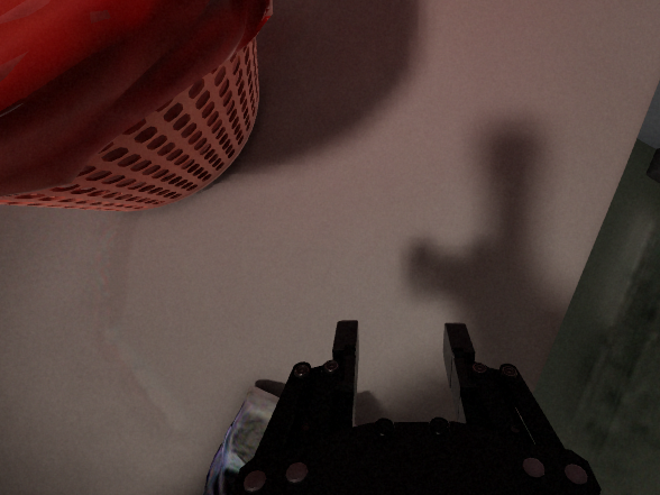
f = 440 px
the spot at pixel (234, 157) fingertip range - 0.233 m
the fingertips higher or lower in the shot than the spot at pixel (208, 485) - higher
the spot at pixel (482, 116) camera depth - 0.390 m
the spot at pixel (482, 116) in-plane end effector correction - right by 0.084 m; up by 0.045 m
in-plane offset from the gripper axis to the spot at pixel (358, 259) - left by 0.025 m; down by 0.057 m
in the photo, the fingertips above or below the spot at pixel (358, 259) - below
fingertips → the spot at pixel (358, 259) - 0.179 m
